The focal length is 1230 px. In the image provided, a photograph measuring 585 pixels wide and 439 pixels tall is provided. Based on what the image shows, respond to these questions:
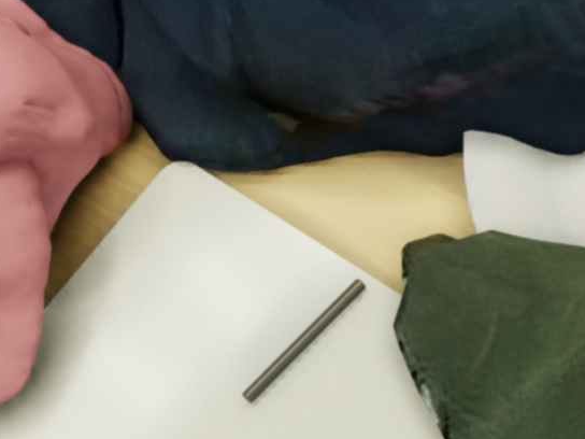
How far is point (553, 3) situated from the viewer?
1.331ft

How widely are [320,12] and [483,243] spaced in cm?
9.7

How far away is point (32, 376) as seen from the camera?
1.397ft

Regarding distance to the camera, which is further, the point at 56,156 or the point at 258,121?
the point at 258,121

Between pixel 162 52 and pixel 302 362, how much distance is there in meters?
0.12

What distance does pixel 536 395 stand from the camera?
1.278 ft

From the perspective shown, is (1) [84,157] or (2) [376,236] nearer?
(1) [84,157]

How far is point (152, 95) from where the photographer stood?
1.482 ft

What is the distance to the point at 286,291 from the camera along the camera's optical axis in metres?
0.43

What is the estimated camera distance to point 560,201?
1.449 ft

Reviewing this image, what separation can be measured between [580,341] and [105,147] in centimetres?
18.1

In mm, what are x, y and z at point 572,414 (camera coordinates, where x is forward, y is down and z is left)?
(383, 61, -88)

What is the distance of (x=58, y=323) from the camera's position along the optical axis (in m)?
0.43

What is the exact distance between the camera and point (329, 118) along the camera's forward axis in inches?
17.26

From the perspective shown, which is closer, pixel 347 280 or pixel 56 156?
pixel 56 156

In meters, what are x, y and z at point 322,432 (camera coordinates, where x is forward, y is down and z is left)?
(0.411, 0.071, -0.010)

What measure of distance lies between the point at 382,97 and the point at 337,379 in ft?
0.32
